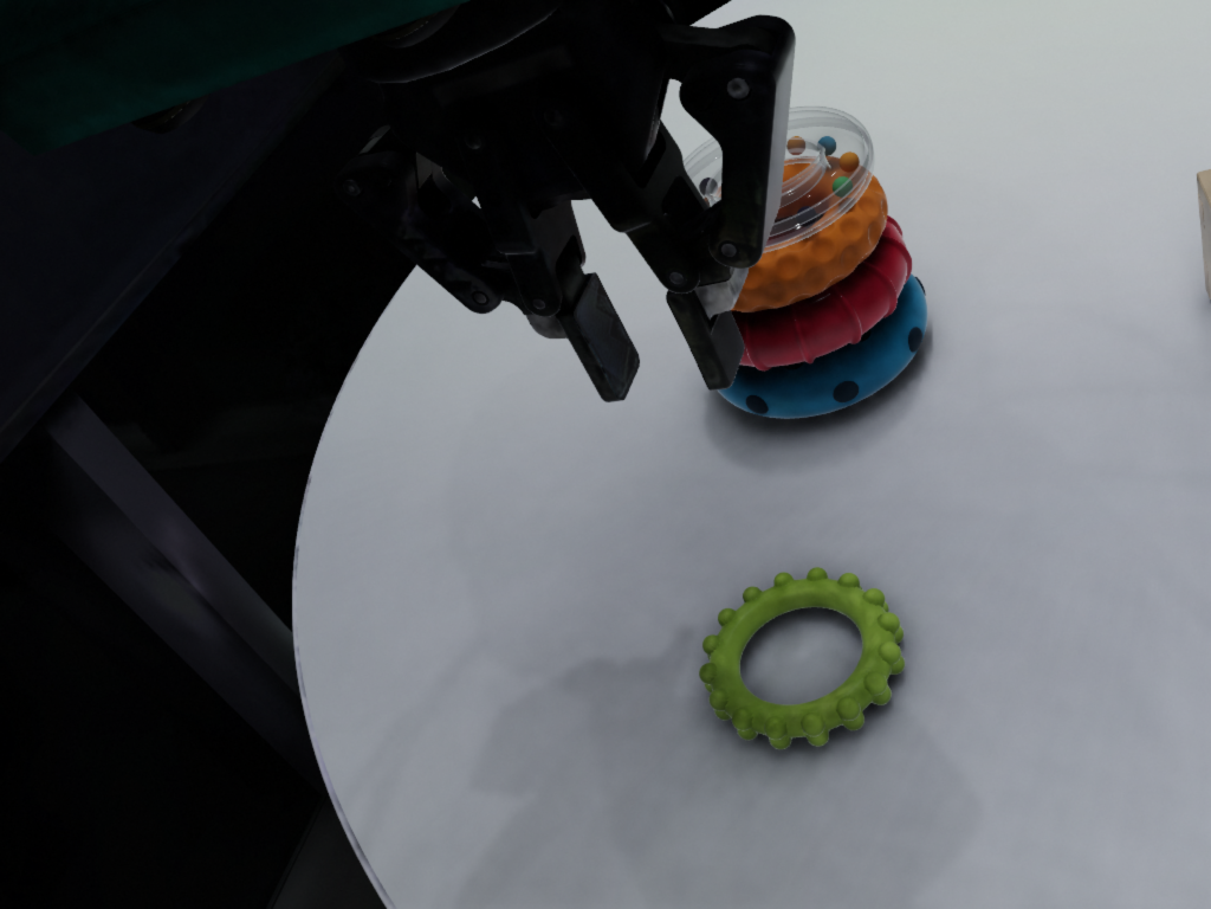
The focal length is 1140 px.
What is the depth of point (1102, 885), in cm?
29.3
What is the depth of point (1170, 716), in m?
0.319
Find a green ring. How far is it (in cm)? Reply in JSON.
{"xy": [857, 603], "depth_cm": 37.7}
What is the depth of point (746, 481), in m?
0.459
